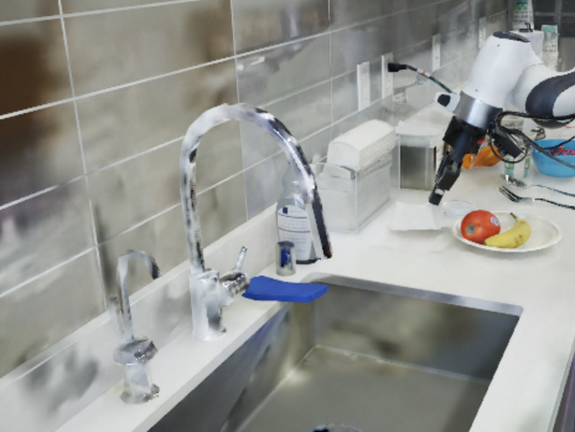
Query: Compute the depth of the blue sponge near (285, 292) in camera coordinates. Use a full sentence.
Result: The depth at the blue sponge near (285, 292) is 1.31 m.
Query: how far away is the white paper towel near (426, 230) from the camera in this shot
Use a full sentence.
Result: The estimated depth of the white paper towel near (426, 230) from the camera is 1.59 m.
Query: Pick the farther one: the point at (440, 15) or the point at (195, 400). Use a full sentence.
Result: Seen from the camera, of the point at (440, 15) and the point at (195, 400) the further one is the point at (440, 15).
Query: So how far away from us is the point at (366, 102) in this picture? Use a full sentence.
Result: From the lens, the point at (366, 102) is about 1.85 m away.
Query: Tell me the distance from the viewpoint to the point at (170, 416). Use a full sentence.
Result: In this image, the depth of the point at (170, 416) is roughly 1.05 m.
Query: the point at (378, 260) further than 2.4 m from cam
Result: Nope.
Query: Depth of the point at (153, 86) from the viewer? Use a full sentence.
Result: The picture puts the point at (153, 86) at a depth of 1.11 m.
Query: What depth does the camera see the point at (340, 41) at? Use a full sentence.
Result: The camera sees the point at (340, 41) at a depth of 1.68 m.
